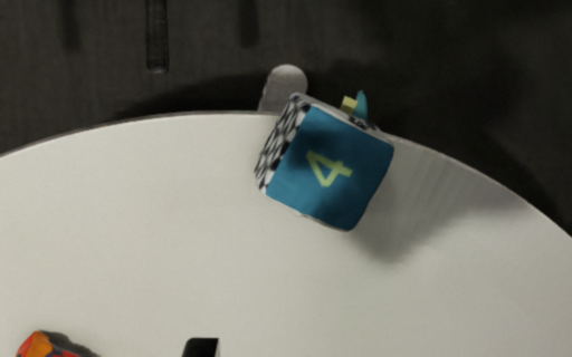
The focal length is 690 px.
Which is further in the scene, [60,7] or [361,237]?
[60,7]

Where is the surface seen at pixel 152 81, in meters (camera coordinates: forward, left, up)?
(1.284, 0.249, 0.180)

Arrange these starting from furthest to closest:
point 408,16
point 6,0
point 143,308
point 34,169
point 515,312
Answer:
point 408,16 → point 6,0 → point 515,312 → point 143,308 → point 34,169

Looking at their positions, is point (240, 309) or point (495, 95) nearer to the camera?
point (240, 309)

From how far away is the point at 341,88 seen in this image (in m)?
1.328

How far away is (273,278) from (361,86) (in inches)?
30.63

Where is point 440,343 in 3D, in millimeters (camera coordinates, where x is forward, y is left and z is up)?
(656, -147, -157)

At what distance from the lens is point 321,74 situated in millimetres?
1317

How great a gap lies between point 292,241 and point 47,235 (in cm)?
21.0

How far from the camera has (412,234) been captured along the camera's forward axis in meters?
0.624

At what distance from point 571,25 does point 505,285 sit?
0.884 meters

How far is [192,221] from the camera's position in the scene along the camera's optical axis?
59.7 centimetres

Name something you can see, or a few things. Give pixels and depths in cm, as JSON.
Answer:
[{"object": "square plush toy", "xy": [312, 181], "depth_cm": 51.4}]

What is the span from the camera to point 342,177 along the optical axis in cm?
51.8

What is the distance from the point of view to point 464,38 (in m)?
1.333

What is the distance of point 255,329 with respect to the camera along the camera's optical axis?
62.9cm

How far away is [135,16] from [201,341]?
1.180m

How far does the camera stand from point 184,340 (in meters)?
0.624
